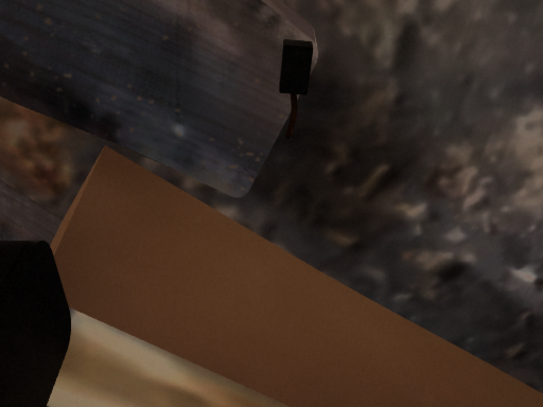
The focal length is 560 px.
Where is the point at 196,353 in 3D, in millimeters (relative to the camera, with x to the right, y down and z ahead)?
(-20, 40, 148)

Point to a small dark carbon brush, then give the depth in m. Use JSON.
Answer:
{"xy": [300, 73], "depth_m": 0.154}

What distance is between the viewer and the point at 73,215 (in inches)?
6.10

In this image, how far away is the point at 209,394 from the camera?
152 mm

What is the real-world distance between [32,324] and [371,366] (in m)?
0.142

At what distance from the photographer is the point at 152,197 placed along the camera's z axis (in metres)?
0.183

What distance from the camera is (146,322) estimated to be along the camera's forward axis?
0.473 ft

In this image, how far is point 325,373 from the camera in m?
0.176

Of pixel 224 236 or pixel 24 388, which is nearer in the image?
pixel 24 388

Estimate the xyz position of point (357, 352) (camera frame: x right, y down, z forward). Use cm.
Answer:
(3.0, 5.2, 19.6)

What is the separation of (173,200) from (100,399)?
67mm

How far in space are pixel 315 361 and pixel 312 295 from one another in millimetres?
32

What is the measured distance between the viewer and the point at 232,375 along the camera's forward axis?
5.91 inches

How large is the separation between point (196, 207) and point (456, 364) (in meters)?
0.130

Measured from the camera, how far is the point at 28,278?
7.6 cm

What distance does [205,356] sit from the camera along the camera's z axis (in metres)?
0.149

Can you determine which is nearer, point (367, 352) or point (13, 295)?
point (13, 295)

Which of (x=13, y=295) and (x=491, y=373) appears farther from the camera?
(x=491, y=373)
